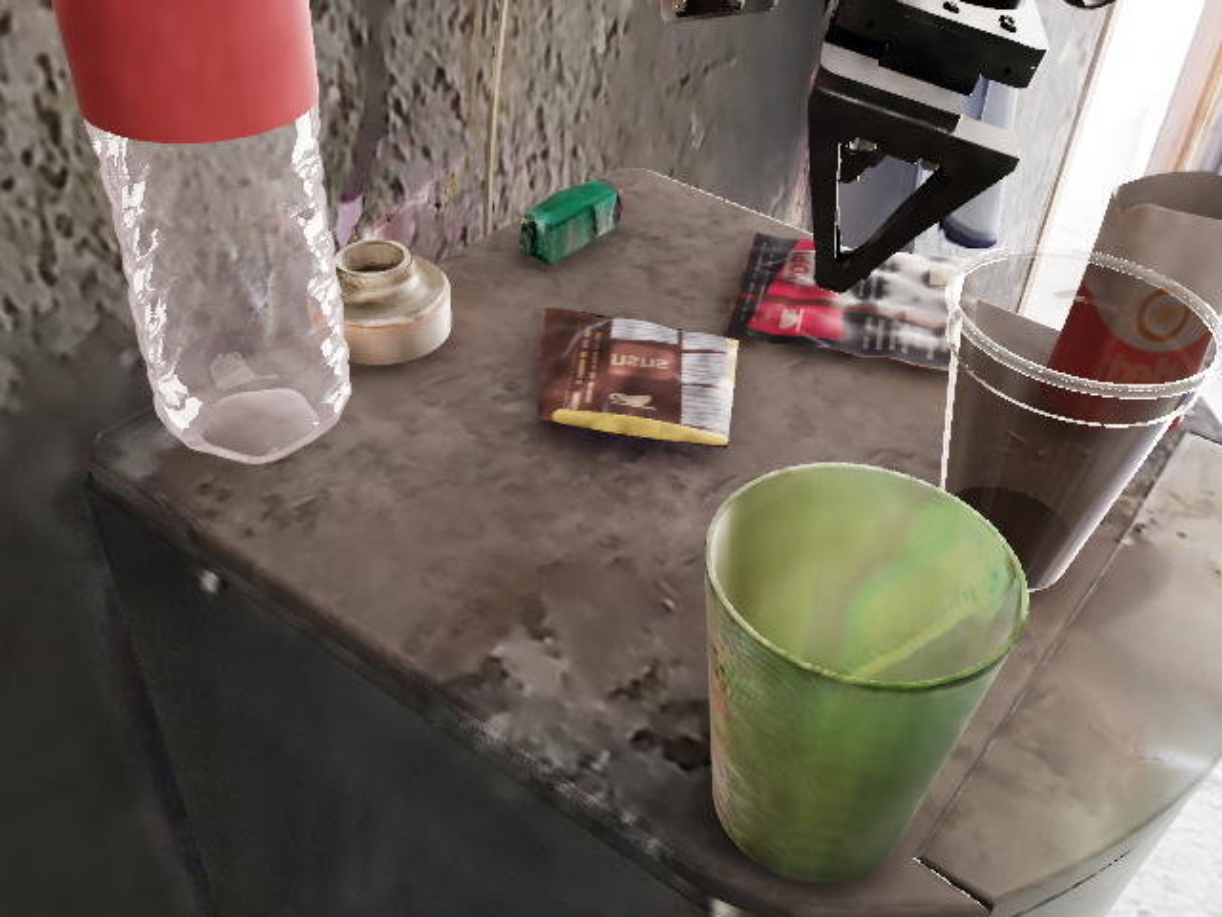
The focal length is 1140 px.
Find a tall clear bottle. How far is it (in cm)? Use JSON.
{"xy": [237, 195], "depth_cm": 31.5}
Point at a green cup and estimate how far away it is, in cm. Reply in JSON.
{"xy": [829, 767], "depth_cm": 23.5}
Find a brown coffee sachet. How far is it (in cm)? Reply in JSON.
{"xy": [676, 377], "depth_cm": 41.9}
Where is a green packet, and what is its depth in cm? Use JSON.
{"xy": [568, 216], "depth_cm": 48.5}
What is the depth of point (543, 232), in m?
0.482
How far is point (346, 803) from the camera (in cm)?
38.3
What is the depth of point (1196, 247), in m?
0.371
